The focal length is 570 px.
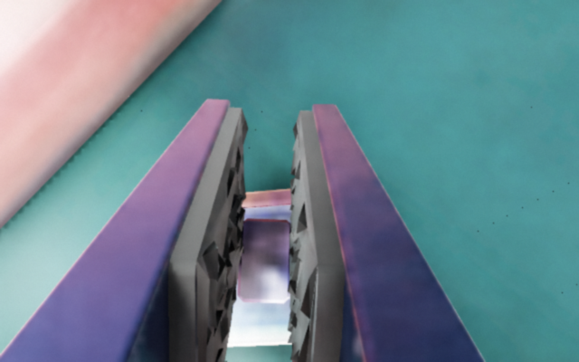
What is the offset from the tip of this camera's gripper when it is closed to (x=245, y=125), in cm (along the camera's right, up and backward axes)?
(-0.3, 0.9, 0.6)

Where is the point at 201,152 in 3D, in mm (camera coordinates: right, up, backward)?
(-10, 3, -63)

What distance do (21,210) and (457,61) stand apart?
100mm

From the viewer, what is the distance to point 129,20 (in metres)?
0.110

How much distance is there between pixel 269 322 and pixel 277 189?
0.091ft

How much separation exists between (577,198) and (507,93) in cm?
2.7

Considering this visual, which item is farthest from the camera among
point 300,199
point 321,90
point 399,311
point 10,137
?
point 321,90

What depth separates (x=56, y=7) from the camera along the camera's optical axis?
0.095 metres

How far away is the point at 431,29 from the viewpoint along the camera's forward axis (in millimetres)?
133

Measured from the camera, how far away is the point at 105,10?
0.103 m

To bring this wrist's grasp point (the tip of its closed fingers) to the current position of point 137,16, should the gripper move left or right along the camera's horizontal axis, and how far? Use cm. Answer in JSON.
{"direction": "left", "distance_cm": 2.6}

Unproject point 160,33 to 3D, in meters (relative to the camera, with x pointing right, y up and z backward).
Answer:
(-0.027, 0.031, -0.120)

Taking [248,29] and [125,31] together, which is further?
[248,29]

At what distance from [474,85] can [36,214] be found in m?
0.099

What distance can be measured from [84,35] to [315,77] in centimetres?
5.0

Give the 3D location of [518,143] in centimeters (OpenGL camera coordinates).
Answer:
(5.0, 0.8, -12.5)

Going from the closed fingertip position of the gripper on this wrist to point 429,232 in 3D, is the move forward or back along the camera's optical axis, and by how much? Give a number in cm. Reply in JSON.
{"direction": "forward", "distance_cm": 2.6}

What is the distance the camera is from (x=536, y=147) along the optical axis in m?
0.125

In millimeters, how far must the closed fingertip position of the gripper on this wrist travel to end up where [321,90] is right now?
42

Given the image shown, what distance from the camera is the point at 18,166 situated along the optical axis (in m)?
0.108

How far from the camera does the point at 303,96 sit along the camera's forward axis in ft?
0.417

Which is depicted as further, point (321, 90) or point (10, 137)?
point (321, 90)

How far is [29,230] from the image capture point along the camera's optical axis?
0.381ft

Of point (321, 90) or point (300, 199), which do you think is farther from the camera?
point (321, 90)

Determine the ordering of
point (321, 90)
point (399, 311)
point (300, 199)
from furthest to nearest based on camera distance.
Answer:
point (321, 90), point (300, 199), point (399, 311)

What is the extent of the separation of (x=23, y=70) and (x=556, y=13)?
4.60 inches

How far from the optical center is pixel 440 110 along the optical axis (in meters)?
0.127
